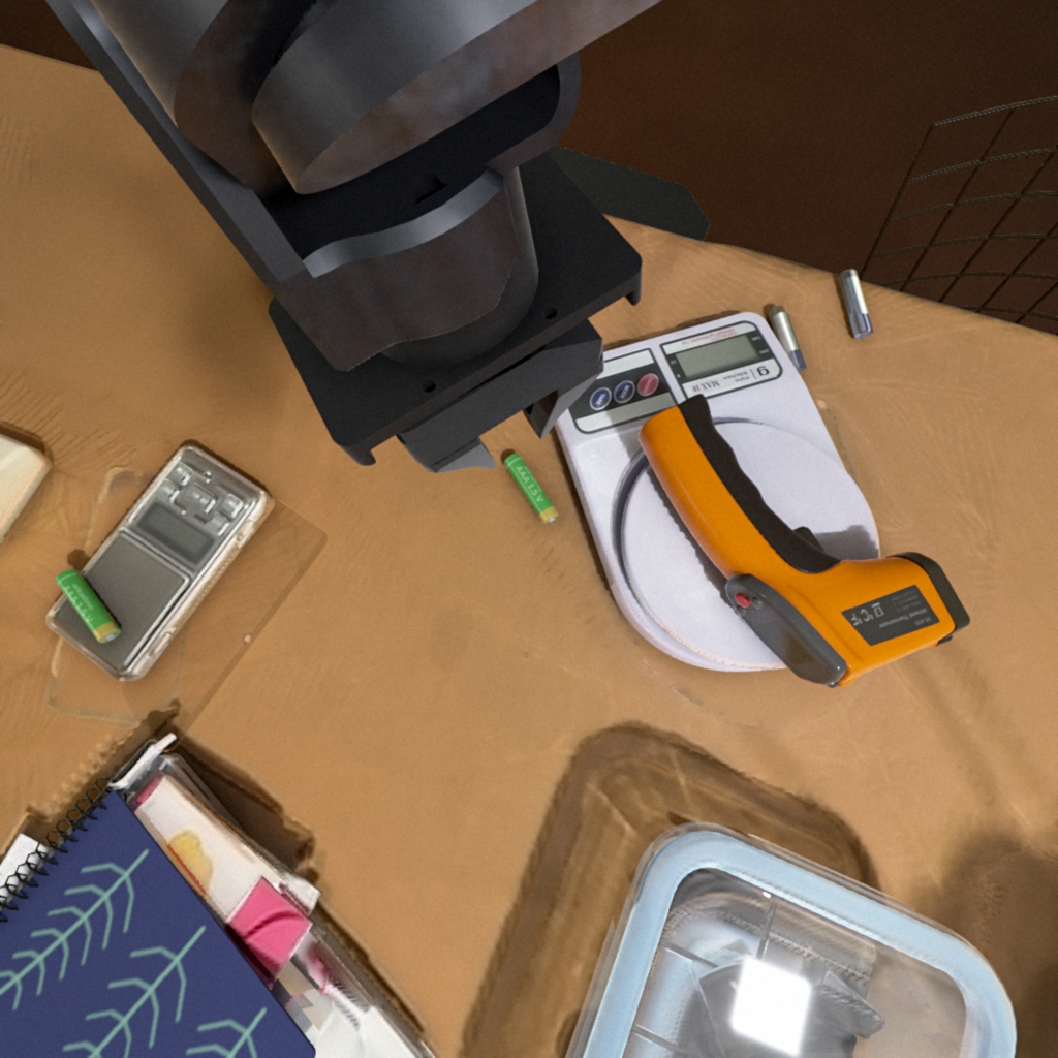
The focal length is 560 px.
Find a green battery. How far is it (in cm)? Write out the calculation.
Location: (520, 468)
Edges: (509, 455), (552, 521)
Size in the image = sqrt((552 - 509)^2 + (521 - 455)^2) = 79 px
Physical size: about 4.5 cm
Depth = focal length * physical size / size in the image = 560 * 4.5 / 79 = 31.9 cm
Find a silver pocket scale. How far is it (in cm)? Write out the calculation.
Location: (230, 573)
Edges: (113, 677), (256, 485)
Size in the image = sqrt((256 - 113)^2 + (677 - 485)^2) = 239 px
Physical size: about 12.2 cm
Depth = focal length * physical size / size in the image = 560 * 12.2 / 239 = 28.6 cm
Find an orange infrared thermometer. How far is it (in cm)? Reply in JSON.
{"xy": [871, 614], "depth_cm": 23.2}
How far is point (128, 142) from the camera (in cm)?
39.4
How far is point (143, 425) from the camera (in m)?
0.34
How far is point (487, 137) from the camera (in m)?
0.11
